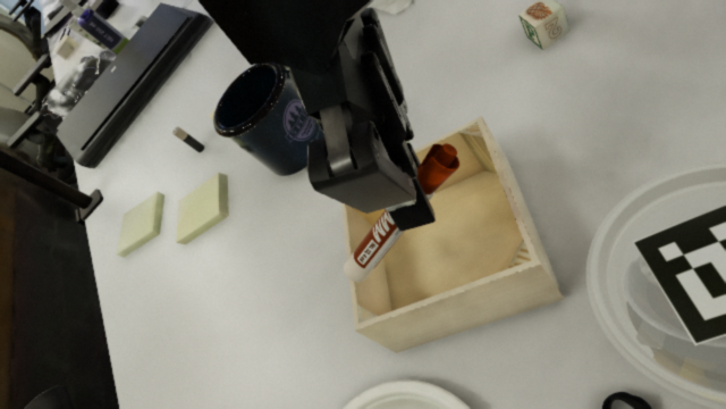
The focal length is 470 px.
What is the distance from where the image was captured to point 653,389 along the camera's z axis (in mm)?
270

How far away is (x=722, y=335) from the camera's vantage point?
8.07 inches

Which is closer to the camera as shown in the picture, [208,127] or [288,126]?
[288,126]

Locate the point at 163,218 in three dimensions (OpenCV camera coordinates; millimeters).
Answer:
(-286, 20, 676)

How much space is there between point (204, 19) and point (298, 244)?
2.143 feet

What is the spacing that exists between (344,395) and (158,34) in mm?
931

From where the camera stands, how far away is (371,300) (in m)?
0.360

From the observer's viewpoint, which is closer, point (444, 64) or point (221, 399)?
point (221, 399)

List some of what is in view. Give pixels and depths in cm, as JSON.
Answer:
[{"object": "small toy cube", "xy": [543, 25], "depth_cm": 42.1}, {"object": "dark flat rectangular slab", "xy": [96, 118], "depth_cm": 96.1}, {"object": "yellow sticky notes", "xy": [141, 227], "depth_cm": 67.5}]

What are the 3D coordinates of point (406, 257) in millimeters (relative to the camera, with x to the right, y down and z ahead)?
(38, 45, 404)

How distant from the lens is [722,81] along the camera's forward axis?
0.336 metres

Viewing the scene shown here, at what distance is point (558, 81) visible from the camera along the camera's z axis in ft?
1.359

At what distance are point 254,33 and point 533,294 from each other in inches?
9.47

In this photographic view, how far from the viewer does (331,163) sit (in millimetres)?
172

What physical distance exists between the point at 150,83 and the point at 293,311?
677mm

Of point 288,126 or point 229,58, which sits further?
point 229,58

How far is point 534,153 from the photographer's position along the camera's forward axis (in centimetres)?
39.1

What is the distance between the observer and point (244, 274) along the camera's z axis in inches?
20.41
